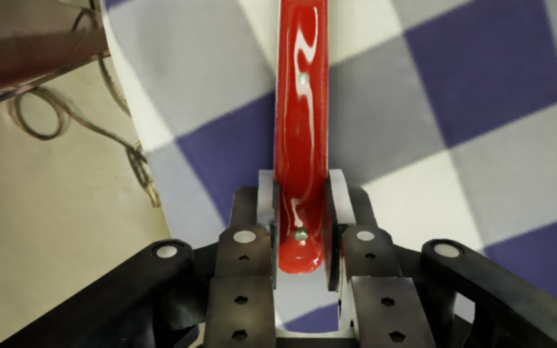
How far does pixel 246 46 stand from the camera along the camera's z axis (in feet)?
0.519

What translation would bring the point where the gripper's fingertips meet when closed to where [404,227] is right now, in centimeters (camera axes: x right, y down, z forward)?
(3.9, 1.3, 1.5)

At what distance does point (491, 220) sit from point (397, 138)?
1.88 inches

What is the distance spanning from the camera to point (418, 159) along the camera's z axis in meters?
0.173

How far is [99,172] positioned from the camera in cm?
100.4

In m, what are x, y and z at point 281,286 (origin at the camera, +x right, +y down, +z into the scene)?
(0.001, 0.043, 0.196)

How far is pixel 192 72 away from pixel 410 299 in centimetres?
10.1

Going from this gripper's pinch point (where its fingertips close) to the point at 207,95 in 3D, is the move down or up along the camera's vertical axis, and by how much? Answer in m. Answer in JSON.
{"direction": "up", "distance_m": 0.032}

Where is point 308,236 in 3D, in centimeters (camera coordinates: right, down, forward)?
(0.9, 2.0, 15.9)

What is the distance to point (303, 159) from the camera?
0.489 ft

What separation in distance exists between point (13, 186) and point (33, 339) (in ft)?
3.444

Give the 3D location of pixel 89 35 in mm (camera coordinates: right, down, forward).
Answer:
(-284, -208, 765)

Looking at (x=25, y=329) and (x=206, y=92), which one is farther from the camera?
(x=206, y=92)

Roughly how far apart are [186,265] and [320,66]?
64 millimetres

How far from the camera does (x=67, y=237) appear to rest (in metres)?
1.070

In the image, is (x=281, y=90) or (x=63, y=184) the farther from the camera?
(x=63, y=184)

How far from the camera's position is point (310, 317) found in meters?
0.202

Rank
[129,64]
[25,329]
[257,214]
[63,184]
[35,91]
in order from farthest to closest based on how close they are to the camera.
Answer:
[63,184]
[35,91]
[129,64]
[257,214]
[25,329]

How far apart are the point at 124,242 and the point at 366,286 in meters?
1.038

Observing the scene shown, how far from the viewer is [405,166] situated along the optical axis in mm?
174

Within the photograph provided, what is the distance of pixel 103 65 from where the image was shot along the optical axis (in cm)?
90.8

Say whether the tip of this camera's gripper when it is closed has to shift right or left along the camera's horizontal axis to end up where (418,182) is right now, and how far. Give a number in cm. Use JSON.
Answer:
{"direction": "right", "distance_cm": 4.2}

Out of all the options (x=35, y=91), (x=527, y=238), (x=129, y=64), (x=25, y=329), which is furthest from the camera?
(x=35, y=91)

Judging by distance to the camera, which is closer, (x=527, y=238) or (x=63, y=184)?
(x=527, y=238)

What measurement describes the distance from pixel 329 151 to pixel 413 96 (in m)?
0.032

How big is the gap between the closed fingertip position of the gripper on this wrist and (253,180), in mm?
18

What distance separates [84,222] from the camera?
3.458ft
